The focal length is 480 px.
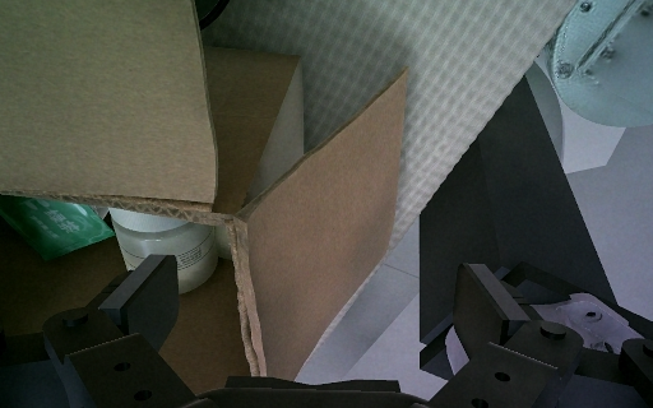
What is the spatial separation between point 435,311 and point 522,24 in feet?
1.028

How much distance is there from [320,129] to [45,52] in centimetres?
22.2

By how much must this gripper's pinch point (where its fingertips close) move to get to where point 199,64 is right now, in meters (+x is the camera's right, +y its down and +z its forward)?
(-0.041, -0.072, 0.013)

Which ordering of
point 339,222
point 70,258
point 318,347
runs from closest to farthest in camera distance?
point 339,222 < point 70,258 < point 318,347

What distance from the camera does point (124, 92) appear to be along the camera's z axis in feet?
0.579

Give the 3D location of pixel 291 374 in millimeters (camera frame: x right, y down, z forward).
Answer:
(-25, 120, 341)

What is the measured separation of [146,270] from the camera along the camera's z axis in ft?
0.423

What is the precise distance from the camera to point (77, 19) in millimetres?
161

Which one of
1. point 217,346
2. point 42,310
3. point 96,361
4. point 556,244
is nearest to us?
point 96,361

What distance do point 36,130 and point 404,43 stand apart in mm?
225

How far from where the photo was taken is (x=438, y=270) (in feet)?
1.816

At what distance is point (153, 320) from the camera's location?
0.126m

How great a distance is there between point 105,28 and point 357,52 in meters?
0.198

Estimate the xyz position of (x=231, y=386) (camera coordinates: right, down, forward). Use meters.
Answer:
(-0.017, 0.032, 0.085)

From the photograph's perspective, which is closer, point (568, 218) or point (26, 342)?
point (26, 342)

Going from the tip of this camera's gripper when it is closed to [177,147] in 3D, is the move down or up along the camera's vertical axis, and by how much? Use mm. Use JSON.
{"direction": "up", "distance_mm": 46}

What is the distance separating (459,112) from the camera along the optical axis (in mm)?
346

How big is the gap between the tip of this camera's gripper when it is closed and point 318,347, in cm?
42.5

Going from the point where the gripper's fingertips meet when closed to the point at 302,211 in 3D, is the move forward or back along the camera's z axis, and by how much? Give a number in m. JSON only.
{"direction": "forward", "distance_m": 0.104}

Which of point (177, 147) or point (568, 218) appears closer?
point (177, 147)

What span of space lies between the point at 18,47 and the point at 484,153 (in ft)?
1.671

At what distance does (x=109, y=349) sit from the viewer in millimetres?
82

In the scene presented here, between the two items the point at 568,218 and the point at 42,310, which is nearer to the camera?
the point at 42,310

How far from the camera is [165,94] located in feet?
0.575

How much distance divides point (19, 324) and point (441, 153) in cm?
35.8

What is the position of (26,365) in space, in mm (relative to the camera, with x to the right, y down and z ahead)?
(-59, 32, 94)

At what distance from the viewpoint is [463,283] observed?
14.0cm
